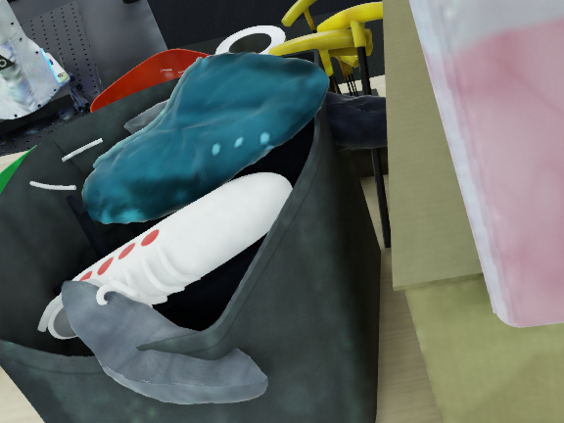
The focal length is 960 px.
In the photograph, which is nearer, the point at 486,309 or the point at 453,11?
the point at 453,11

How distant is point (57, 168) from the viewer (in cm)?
101.2

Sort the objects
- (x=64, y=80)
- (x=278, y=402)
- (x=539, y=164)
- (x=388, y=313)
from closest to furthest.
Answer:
(x=539, y=164) < (x=278, y=402) < (x=388, y=313) < (x=64, y=80)

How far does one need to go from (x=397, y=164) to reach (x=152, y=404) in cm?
28.1

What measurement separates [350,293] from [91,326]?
233 millimetres

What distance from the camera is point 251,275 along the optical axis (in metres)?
0.733

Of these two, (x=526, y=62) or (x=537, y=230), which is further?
(x=537, y=230)

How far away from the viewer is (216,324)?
0.716m

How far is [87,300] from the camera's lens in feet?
2.726

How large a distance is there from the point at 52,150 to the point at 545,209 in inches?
24.47

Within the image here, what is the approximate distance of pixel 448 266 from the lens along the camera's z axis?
65.3 centimetres

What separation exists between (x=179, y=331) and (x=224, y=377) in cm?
6.9

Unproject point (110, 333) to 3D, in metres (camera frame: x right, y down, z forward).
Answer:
(-0.142, 0.101, 0.789)

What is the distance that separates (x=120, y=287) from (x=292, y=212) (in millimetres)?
165

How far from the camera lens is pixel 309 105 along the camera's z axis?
823mm

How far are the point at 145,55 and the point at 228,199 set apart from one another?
1.201 m

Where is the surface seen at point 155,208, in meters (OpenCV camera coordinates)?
(-0.121, -0.003, 0.909)

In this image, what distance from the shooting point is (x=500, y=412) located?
73.4 centimetres

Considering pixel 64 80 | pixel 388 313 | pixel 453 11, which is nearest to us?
pixel 453 11

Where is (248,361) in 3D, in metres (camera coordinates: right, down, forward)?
(-0.026, 0.114, 0.725)

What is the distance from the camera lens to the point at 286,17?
120.8 cm

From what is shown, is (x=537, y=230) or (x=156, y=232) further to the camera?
(x=156, y=232)

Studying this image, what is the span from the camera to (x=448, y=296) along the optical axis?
65.5cm
